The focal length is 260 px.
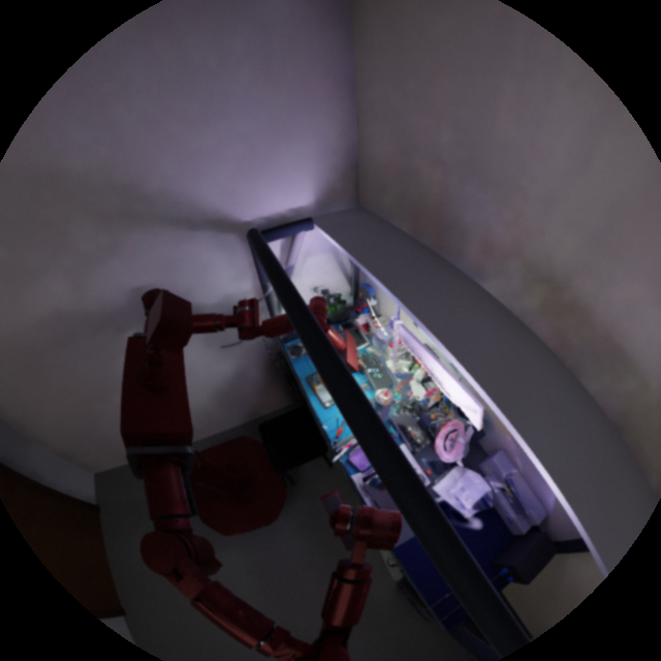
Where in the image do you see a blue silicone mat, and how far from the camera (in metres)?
[328, 416], 0.886 metres

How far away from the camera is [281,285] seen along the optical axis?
0.561 metres

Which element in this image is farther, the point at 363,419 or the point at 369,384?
the point at 369,384

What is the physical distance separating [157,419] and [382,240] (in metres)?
0.775

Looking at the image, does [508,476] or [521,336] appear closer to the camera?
[521,336]

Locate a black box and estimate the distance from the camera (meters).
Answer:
(504, 560), 0.412 meters

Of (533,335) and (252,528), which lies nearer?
(533,335)

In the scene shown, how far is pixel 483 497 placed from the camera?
565 millimetres

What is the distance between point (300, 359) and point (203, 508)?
1.071 meters

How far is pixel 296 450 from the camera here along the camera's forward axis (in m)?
1.173

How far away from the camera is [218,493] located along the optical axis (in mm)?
1146

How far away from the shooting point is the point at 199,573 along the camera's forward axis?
0.245 meters

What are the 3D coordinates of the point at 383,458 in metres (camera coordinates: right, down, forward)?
(0.070, 0.168, 0.303)

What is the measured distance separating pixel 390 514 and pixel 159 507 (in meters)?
0.426

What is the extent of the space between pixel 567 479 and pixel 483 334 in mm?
347

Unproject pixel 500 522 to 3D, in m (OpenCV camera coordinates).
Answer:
(0.566, 0.638, 0.544)

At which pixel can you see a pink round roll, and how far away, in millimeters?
(460,437), 622 millimeters

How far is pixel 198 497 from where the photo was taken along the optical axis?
112.6 centimetres

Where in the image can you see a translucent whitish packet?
(468, 491)

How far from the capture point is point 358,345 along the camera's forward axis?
41.50 inches

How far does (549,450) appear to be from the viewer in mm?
290
